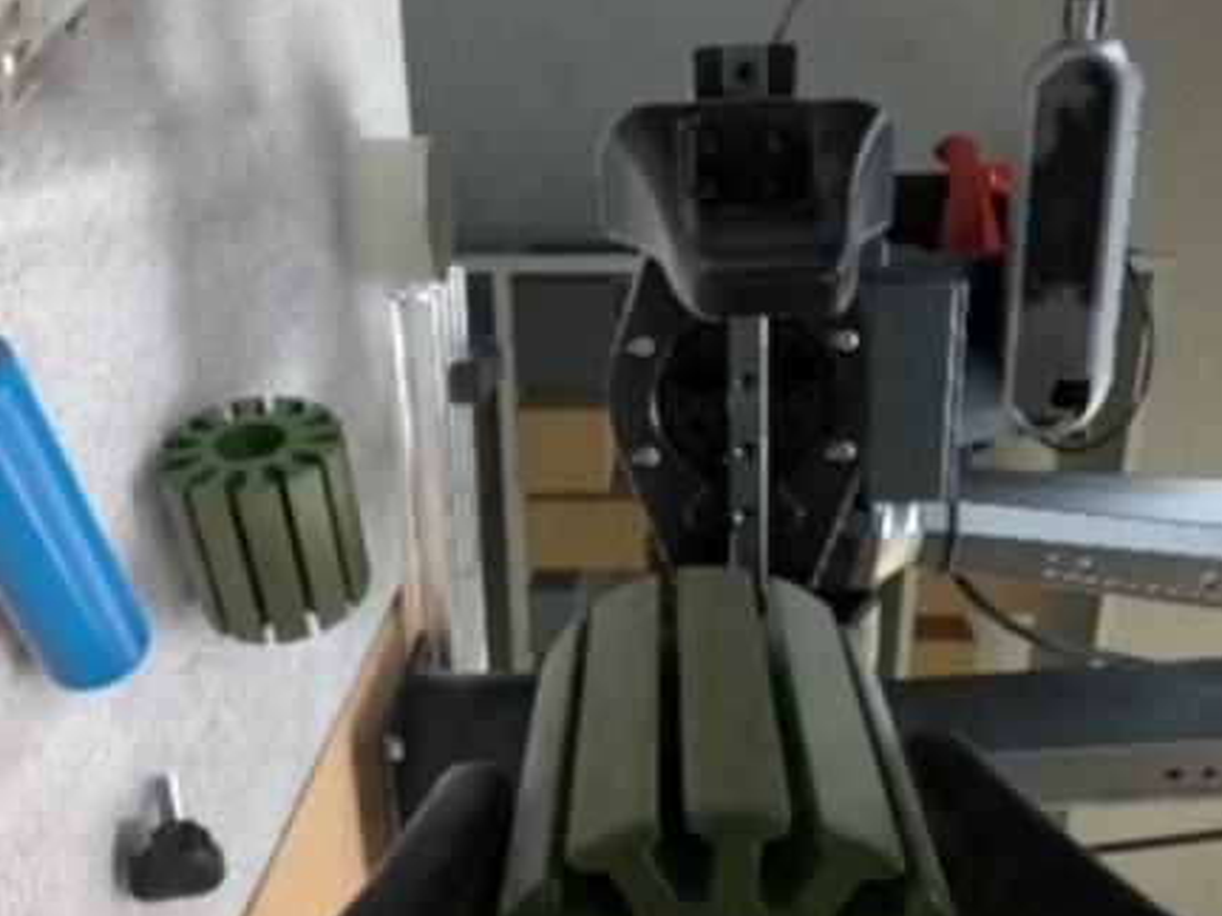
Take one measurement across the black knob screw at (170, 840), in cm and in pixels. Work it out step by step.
Actual size ≈ 2.6 cm
Endpoints: (162, 777), (179, 898)
Size in the image = √((179 − 162)² + (898 − 777)²) = 122 px
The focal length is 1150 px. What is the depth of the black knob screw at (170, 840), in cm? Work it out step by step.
Depth = focal length × actual size / size in the image = 1150 × 2.6 / 122 = 24.5 cm
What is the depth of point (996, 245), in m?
0.296
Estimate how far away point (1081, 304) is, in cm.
25.3
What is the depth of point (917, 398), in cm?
24.8
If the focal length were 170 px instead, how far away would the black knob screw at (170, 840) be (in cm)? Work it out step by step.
Depth = focal length × actual size / size in the image = 170 × 2.6 / 122 = 3.6 cm
